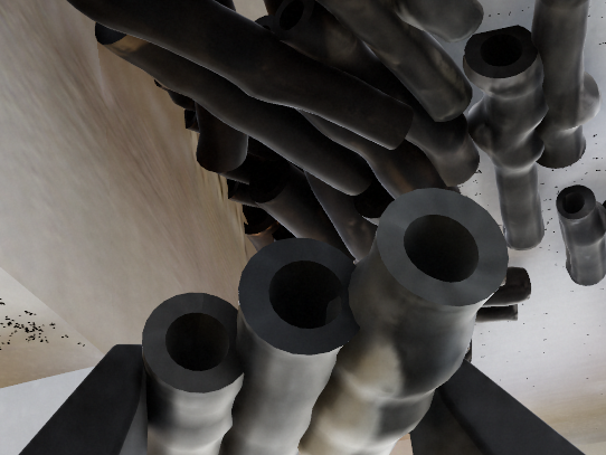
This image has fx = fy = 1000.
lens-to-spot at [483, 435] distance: 4.0 inches
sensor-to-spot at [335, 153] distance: 10.3 inches
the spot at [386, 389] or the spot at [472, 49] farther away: the spot at [472, 49]
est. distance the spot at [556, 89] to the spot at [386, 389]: 6.2 inches
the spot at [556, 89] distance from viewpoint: 9.7 inches
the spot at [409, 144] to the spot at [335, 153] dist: 0.7 inches
